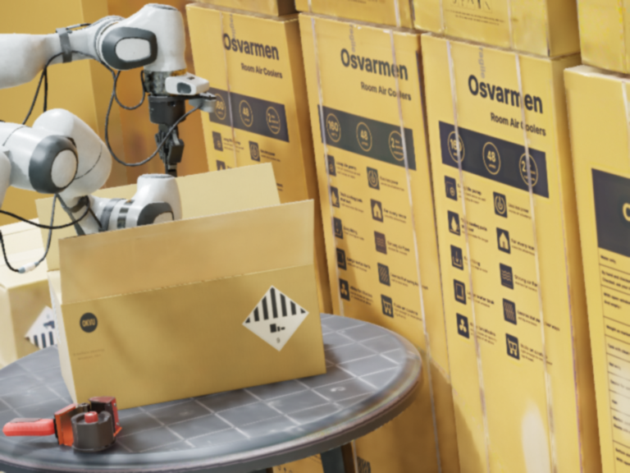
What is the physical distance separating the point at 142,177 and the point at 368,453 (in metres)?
0.930

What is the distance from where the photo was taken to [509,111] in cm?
395.8

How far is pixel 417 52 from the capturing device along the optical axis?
4.265 metres

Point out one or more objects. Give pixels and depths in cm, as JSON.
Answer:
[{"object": "red tape dispenser", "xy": [76, 429], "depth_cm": 400.3}, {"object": "brown cardboard box", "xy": [225, 311], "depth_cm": 424.0}]

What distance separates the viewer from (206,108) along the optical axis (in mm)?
4471

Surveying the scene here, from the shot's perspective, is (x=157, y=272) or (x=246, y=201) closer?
(x=157, y=272)

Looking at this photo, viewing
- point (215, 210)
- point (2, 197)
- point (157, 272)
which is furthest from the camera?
point (215, 210)

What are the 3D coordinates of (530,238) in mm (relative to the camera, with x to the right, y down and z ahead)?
(392, 4, 3987)

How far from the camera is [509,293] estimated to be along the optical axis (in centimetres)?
409.9

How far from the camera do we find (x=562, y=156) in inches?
151.37

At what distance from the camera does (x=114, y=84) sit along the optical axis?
14.650 ft

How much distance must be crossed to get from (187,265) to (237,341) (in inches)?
7.42

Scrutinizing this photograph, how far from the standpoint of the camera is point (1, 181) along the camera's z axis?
3801 mm

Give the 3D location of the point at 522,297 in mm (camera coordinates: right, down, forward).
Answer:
(385, 113, 4058)

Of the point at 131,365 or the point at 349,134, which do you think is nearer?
the point at 131,365

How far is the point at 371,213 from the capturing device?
4.568 m

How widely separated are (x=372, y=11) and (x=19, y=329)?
1.394 metres

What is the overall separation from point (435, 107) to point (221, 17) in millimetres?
889
